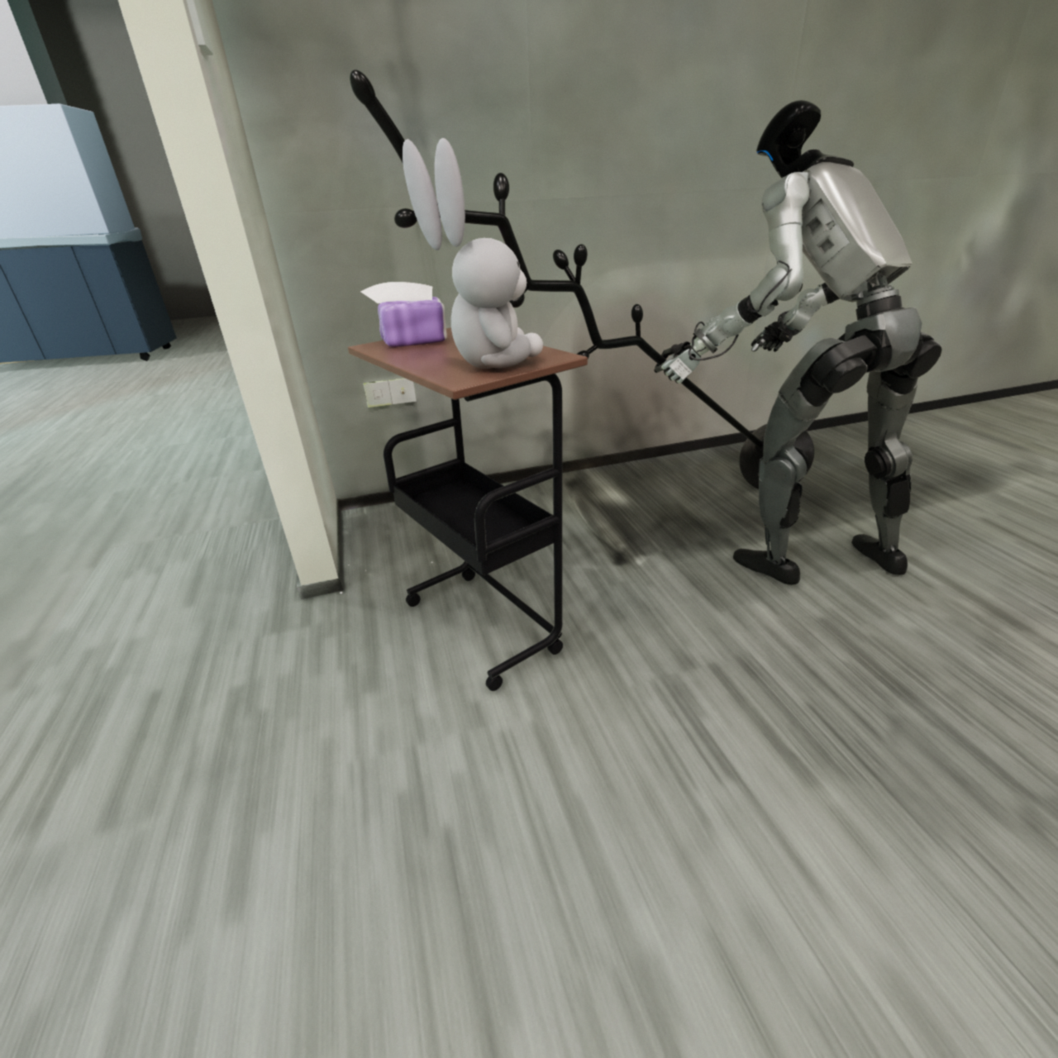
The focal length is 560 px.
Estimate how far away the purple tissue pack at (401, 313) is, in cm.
114.5
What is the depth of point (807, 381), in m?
1.30
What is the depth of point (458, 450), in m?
1.50
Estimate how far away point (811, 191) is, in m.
1.23
